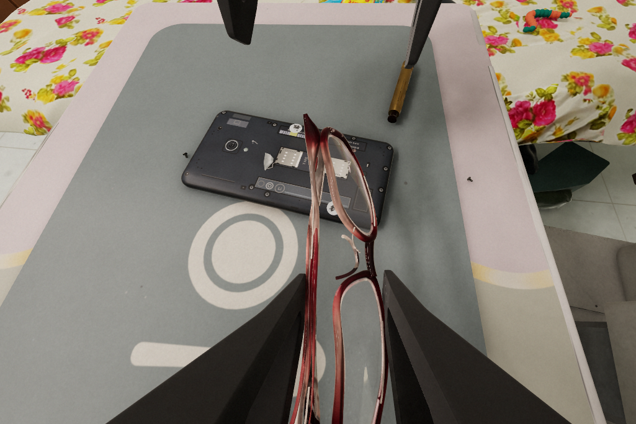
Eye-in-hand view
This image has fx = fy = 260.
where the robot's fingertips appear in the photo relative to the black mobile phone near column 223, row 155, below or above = Below
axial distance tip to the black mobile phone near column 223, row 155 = 0.105 metres
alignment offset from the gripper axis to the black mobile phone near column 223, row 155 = Left: 0.096 metres, then up: 0.025 metres
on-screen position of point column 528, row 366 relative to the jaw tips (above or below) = Below
